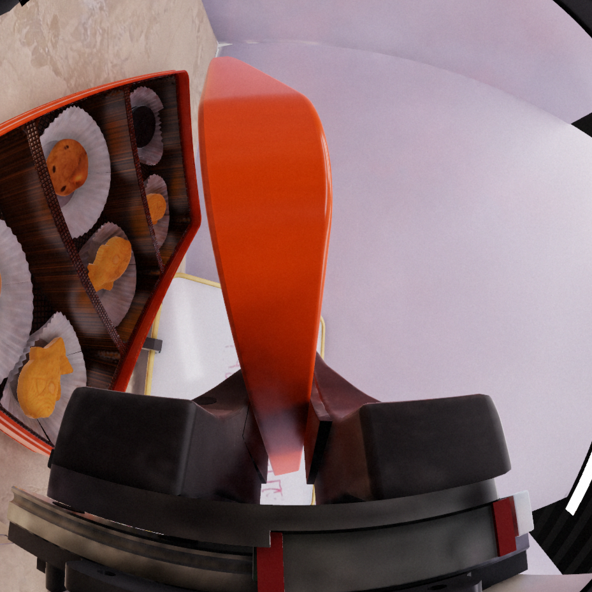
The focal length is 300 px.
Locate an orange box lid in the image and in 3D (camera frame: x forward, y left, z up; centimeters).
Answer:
(276, 282), at (4.4, 0.3, 0.2)

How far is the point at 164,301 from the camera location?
34.8 centimetres

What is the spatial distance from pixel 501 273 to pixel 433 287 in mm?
174

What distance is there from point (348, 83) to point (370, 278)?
40.0 centimetres

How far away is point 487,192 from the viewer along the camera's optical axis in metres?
0.519

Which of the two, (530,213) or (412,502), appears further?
(530,213)

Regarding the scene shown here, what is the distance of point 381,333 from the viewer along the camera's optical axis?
1.784ft

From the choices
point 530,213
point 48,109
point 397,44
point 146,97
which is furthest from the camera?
point 530,213

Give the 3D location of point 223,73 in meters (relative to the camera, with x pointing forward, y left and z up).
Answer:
(0.065, 0.019, 0.060)

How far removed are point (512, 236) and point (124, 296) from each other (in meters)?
0.697

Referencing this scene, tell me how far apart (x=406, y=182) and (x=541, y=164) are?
1.304 feet

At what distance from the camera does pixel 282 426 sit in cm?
9.0

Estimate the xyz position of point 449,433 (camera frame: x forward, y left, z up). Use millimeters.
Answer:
(32, -19, -17)

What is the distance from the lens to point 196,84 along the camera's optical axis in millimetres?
404

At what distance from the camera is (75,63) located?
14.4cm

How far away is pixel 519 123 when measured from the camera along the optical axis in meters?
0.503

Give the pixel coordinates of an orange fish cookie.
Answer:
(34, 404)

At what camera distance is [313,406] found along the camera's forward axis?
0.232 ft

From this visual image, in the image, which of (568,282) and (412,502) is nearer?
(412,502)
